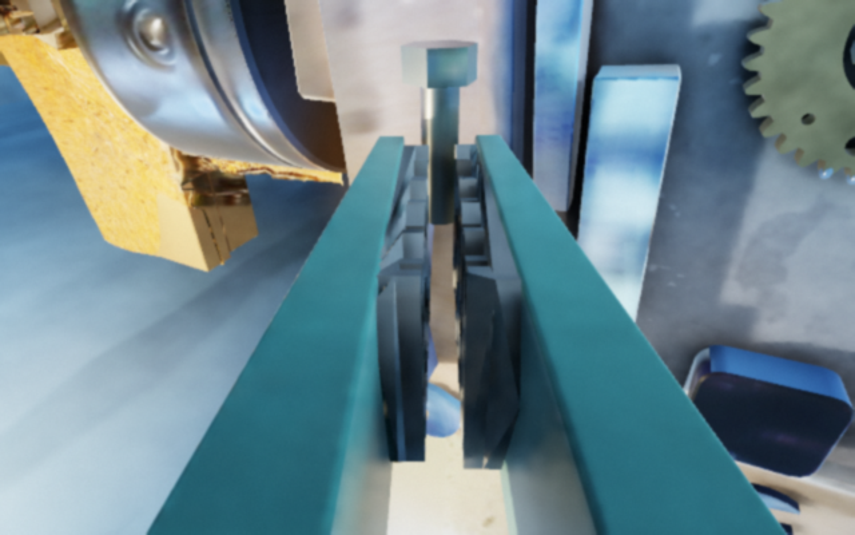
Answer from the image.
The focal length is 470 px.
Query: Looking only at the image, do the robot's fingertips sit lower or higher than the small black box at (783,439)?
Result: higher
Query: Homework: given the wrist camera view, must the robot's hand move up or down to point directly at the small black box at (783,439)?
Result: down
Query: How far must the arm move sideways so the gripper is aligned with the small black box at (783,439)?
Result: right: 13.5 centimetres
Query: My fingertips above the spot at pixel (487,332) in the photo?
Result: yes
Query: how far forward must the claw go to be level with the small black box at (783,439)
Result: 4.9 centimetres
